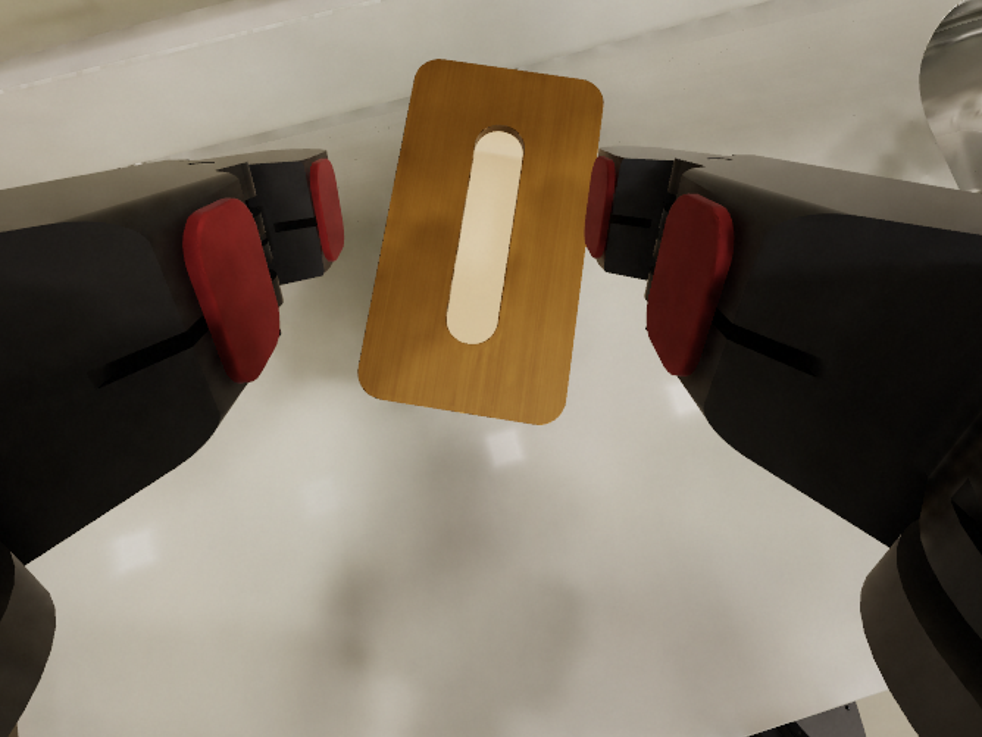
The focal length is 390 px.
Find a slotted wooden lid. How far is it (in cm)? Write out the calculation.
Position in the image: (544, 103)
Edges: (457, 411), (513, 69)
Apparent size = √((513 − 457)² + (411 − 69)²) = 347 px
Actual size ≈ 22.0 cm
Depth = focal length × actual size ÷ apparent size = 390 × 22.0 ÷ 347 = 24.7 cm
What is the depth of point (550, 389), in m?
0.226
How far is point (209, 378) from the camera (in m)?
0.067
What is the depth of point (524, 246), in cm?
23.7
